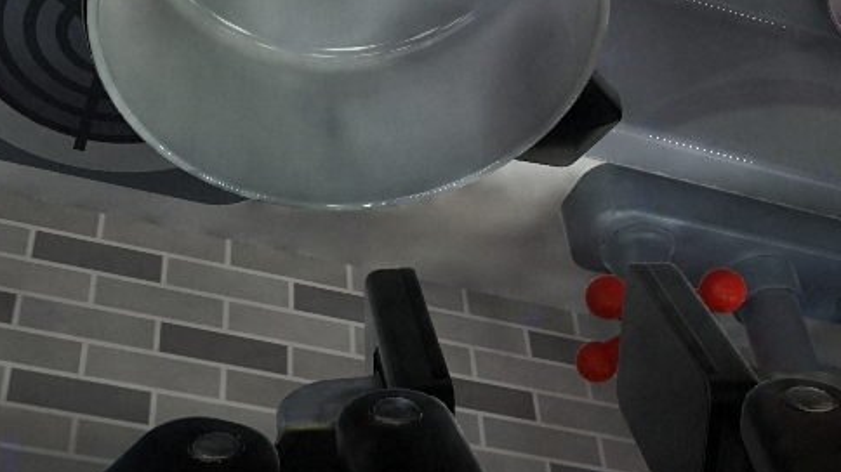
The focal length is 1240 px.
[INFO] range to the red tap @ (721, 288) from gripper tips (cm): 22.6
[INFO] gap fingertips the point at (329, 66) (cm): 21.3
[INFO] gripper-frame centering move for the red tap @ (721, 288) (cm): right by 10.1, down by 7.7
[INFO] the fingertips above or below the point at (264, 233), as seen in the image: below
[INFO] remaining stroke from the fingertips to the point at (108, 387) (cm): 19.1
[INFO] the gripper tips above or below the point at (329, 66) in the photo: below
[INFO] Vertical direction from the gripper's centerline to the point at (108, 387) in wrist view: down
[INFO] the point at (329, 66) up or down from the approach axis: down
